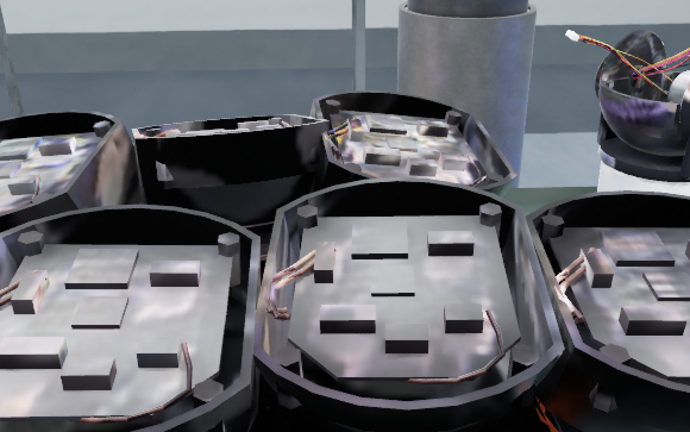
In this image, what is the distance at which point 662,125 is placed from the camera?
0.412 metres

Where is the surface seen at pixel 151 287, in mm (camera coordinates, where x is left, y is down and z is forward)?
(45, 17, 165)

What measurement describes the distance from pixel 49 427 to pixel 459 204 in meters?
0.117

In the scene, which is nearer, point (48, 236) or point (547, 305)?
point (547, 305)

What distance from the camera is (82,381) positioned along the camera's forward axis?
136 mm

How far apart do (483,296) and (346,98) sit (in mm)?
136

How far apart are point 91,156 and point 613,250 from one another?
158 mm

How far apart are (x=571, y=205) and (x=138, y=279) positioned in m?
0.115

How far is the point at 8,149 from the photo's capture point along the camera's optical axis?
0.805 ft

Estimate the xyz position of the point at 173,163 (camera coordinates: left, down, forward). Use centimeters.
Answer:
(5.4, -1.6, 22.3)

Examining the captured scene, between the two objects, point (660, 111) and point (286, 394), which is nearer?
point (286, 394)

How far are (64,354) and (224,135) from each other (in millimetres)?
92

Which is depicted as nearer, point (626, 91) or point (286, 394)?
point (286, 394)

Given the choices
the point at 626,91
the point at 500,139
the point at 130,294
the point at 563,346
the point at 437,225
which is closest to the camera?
the point at 563,346

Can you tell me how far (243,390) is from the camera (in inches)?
5.28

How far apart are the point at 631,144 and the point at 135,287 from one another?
364 millimetres

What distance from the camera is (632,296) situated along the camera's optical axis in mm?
160

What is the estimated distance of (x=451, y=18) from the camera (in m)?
0.749

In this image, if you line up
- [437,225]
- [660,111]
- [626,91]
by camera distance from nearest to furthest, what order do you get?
[437,225], [660,111], [626,91]

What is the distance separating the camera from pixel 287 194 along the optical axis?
0.788 feet

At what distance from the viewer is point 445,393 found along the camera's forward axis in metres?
0.172

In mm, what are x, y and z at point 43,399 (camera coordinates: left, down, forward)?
(57, 35, 135)

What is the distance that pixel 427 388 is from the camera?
0.570 ft
